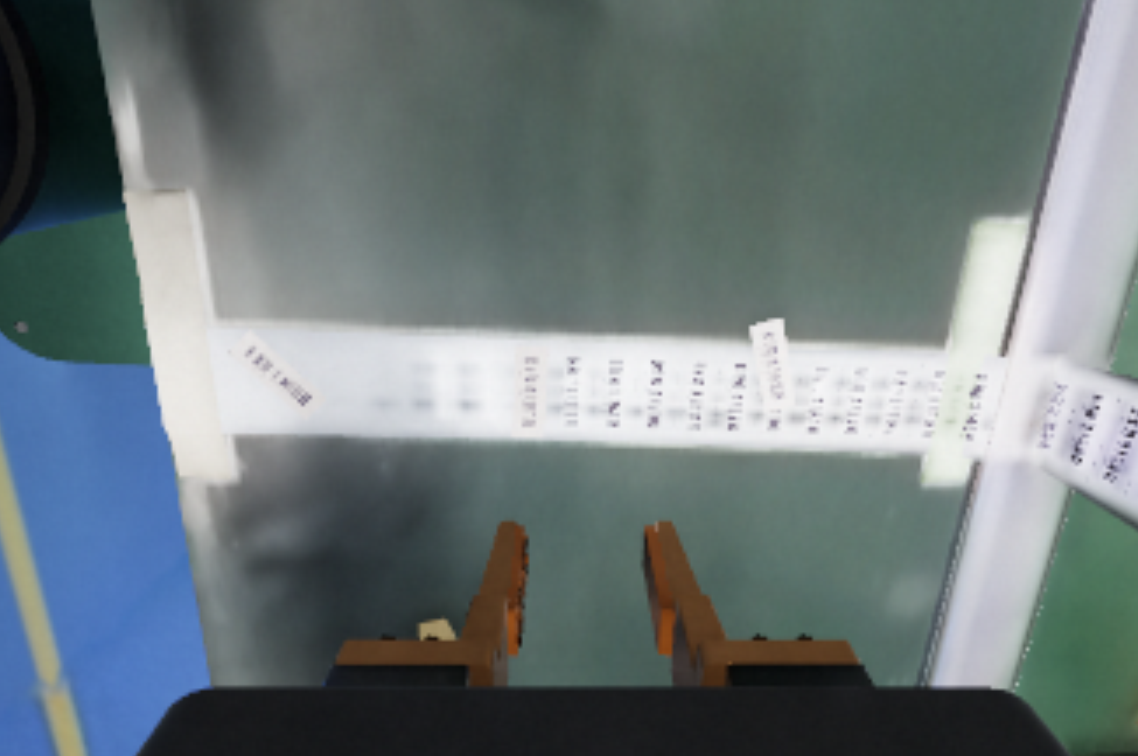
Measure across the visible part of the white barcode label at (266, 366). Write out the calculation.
True span ≈ 3.3 cm
Opposite edges: (238, 341), (316, 409)
Apparent span = √((316 − 238)² + (409 − 341)²) = 103 px
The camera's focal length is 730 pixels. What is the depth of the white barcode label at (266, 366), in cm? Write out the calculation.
Distance from the camera = focal length × true span ÷ apparent span = 730 × 3.3 ÷ 103 = 23.4 cm
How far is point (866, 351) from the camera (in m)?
0.256
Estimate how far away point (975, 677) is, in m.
0.305
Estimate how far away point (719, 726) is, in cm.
10.6
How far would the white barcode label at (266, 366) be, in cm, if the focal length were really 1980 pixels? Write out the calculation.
Distance from the camera = focal length × true span ÷ apparent span = 1980 × 3.3 ÷ 103 = 63.4 cm
